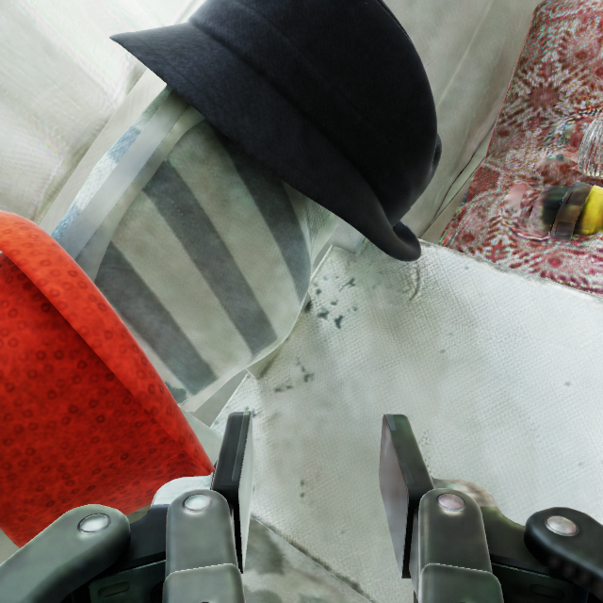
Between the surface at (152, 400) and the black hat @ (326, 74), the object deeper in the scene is the black hat @ (326, 74).
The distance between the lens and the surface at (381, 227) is 364 mm.
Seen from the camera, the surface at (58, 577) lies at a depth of 91 mm.
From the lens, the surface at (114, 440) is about 275 mm away.
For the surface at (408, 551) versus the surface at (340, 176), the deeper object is the surface at (340, 176).
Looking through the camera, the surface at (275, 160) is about 291 mm away.
